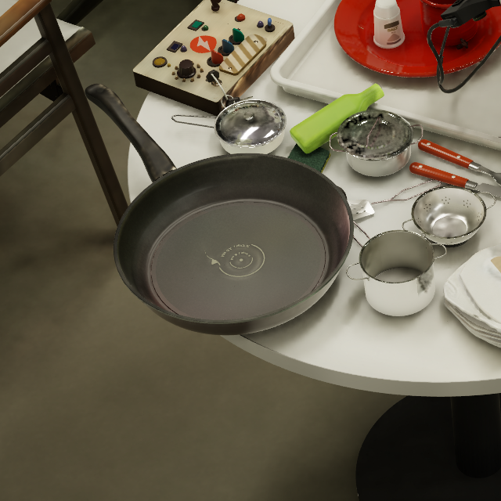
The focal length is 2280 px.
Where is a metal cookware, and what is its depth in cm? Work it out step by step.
Pixel: (377, 138)
Edge pixels: (336, 134), (409, 134)
Span in pixels = 409 - 336 = 73 px
Actual span: about 10.0 cm
Distance = focal length * actual span / span in pixels = 2280 * 10.0 / 73 = 312.3 cm
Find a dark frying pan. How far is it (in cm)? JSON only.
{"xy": [207, 264], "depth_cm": 298.6}
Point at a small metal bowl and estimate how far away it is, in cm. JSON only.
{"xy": [446, 206], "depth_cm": 301.5}
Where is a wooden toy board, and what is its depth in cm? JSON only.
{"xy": [214, 63], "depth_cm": 323.7}
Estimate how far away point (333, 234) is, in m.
2.996
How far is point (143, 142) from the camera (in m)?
3.066
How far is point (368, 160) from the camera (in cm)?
305.6
